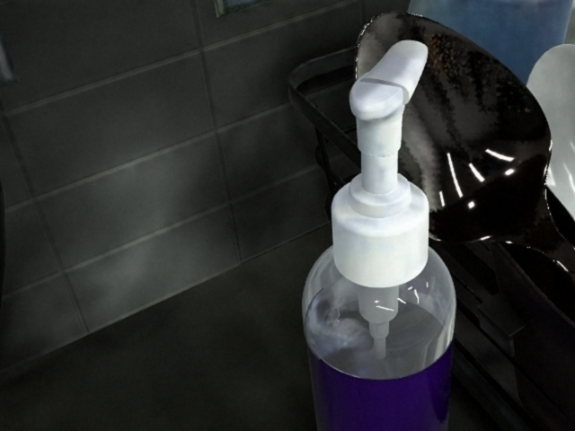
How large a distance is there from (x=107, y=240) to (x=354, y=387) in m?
0.211

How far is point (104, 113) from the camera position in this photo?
352 mm

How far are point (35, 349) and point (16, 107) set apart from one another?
143mm

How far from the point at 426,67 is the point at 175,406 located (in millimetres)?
228

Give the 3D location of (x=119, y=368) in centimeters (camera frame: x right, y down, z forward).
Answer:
(-9.0, 8.2, 39.4)

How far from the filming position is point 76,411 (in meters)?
0.375

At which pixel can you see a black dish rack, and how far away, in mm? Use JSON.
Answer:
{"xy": [328, 127], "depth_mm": 334}

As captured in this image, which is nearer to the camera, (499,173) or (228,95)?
(499,173)

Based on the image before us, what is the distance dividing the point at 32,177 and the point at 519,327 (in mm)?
234

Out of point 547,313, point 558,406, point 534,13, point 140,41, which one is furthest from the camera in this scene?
point 140,41

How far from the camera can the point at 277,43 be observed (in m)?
0.381

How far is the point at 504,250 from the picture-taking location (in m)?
0.218

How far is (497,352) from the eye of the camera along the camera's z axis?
0.355 meters

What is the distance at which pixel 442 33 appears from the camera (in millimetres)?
219

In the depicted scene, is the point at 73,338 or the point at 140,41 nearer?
the point at 140,41

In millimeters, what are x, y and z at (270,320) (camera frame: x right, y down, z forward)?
(-9, 59, 412)

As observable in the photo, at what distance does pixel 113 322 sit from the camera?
1.383 feet

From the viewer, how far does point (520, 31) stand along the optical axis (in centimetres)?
31.0
